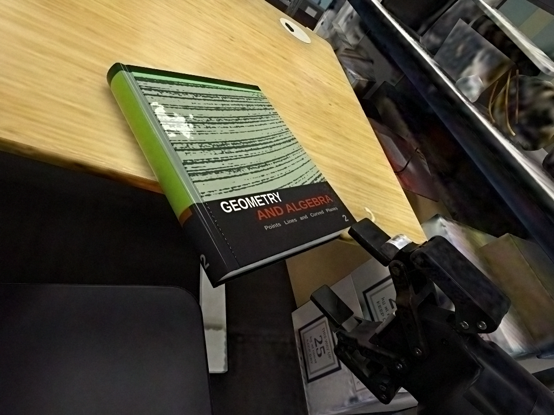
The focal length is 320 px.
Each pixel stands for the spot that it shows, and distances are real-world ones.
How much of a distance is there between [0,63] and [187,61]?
0.738 ft

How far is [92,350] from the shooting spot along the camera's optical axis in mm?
159

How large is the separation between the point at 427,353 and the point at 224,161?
0.764 ft

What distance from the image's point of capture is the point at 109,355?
0.532ft

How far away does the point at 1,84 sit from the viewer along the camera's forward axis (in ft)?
0.884

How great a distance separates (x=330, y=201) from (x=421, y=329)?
0.627 feet

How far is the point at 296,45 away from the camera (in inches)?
30.64

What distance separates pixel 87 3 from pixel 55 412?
18.14 inches

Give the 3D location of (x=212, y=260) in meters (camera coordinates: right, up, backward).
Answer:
(-0.050, -0.042, -0.253)

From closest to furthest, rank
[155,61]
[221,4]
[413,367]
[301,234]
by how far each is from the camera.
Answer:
[413,367] → [301,234] → [155,61] → [221,4]

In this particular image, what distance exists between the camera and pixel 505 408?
0.601 ft

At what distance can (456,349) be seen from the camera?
20.3 cm

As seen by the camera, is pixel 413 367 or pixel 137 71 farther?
pixel 137 71

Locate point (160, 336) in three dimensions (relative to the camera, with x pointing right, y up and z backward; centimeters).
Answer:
(-6.5, -7.2, -18.1)

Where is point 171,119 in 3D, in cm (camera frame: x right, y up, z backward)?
(-10.3, 8.6, -31.5)

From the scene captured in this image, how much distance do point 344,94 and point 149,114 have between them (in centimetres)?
55.9

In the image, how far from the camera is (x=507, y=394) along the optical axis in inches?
7.35

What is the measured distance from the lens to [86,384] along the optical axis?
0.493 feet

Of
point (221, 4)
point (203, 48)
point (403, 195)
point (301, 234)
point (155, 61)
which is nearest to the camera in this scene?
point (301, 234)

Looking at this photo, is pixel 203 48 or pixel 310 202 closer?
pixel 310 202

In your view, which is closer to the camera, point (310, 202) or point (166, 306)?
point (166, 306)

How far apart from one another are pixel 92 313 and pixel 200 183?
14.1 centimetres

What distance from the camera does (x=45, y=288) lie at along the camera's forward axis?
165 mm
